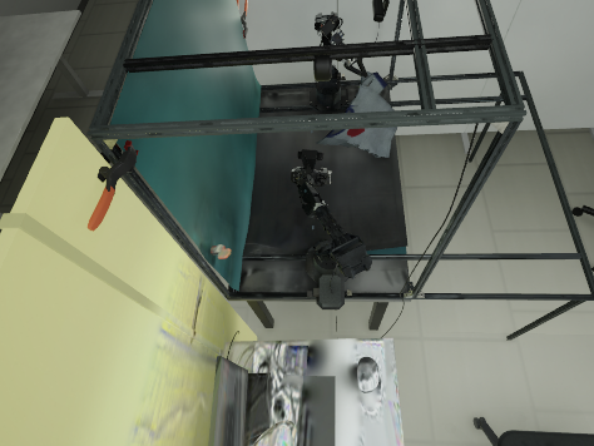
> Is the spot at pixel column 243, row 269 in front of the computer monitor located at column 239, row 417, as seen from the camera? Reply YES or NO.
NO
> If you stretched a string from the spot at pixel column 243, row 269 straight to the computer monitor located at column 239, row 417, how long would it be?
about 1.9ft
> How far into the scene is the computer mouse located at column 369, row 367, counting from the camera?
about 4.6ft
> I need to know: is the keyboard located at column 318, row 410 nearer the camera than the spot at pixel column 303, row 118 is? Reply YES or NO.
NO
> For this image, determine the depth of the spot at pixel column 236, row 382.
about 4.1ft
